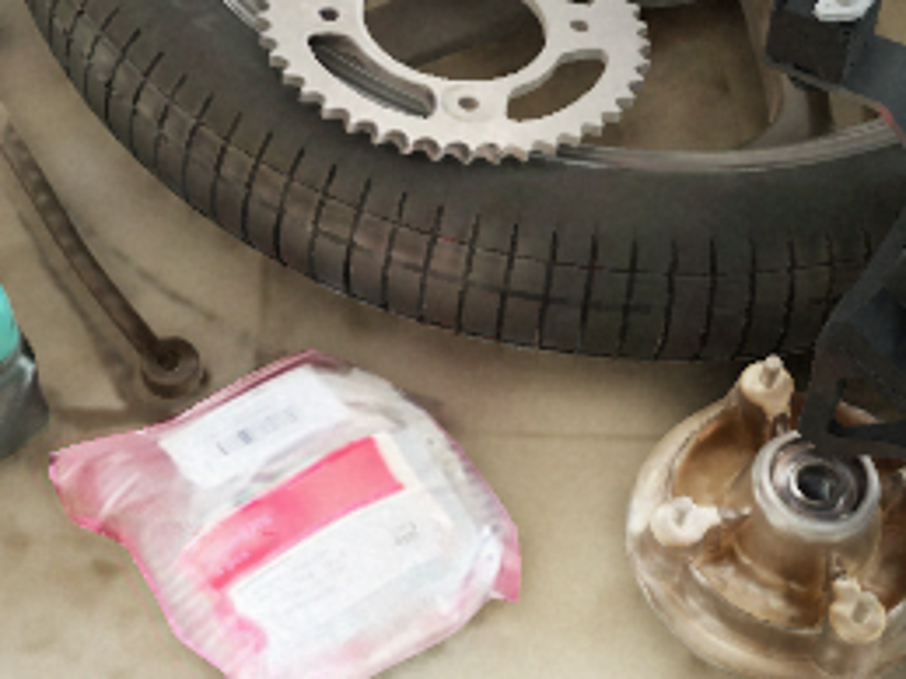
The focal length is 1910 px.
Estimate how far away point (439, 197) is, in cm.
75.9
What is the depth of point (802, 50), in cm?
55.2
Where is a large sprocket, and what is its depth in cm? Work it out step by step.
Location: (299, 8)
Opposite edges: (270, 64), (649, 64)
Apparent span = 649 - 270 = 379 px
True span: about 16.0 cm
Distance from the camera = focal length * true span / apparent span = 1910 * 16.0 / 379 = 80.6 cm
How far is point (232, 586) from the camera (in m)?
0.746
